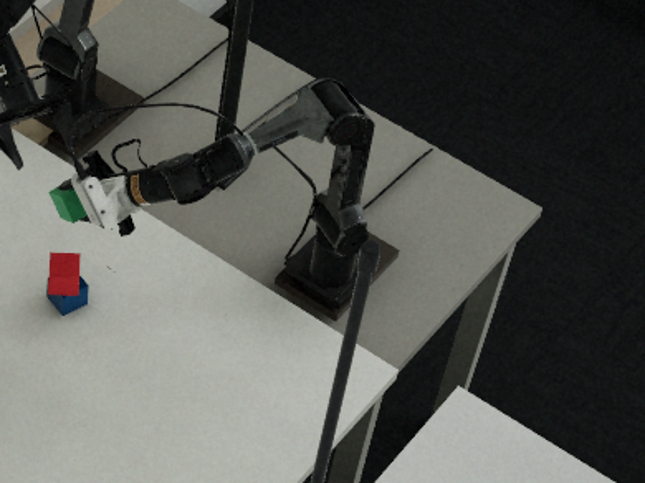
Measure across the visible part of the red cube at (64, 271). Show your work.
Physical size ≈ 7.1 cm
Edge pixels: (63, 296), (65, 253)
Size in pixels = √((65 − 63)² + (296 − 253)²) = 43 px
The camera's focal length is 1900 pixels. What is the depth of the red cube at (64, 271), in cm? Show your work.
Distance = focal length × physical size / size in pixels = 1900 × 7.1 / 43 = 313.7 cm
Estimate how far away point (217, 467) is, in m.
2.986
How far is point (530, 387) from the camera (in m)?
4.058
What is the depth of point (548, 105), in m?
4.615
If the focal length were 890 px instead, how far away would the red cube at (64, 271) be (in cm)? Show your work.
Distance = focal length × physical size / size in pixels = 890 × 7.1 / 43 = 147.0 cm
